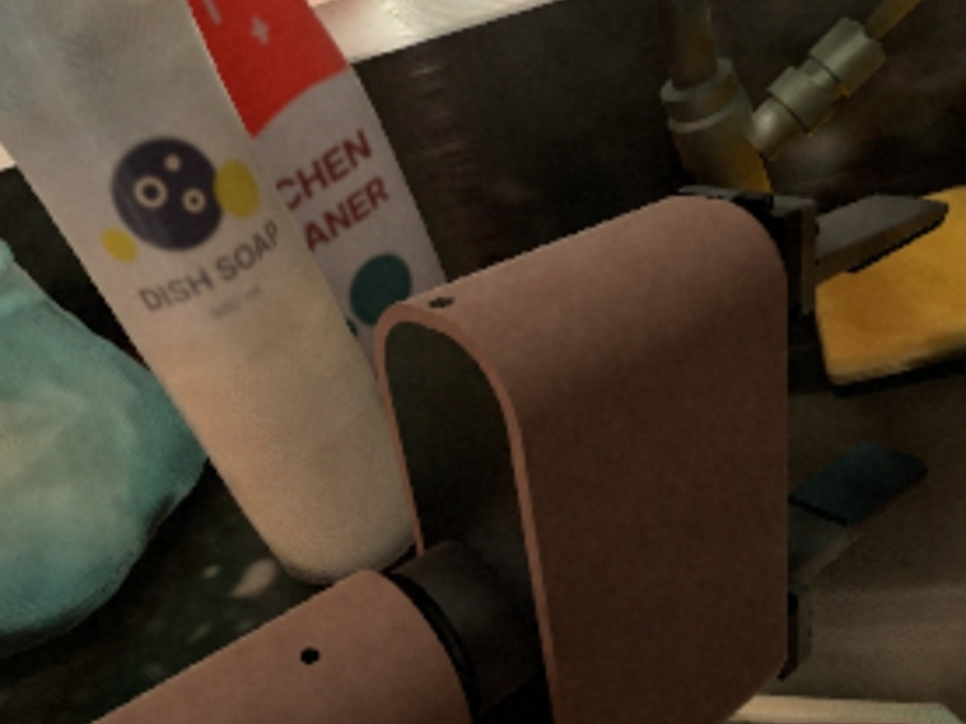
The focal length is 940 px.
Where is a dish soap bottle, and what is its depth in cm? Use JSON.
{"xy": [131, 124], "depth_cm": 23.4}
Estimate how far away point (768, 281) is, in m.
0.204
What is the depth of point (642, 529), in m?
0.200
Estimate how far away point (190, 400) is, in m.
0.282
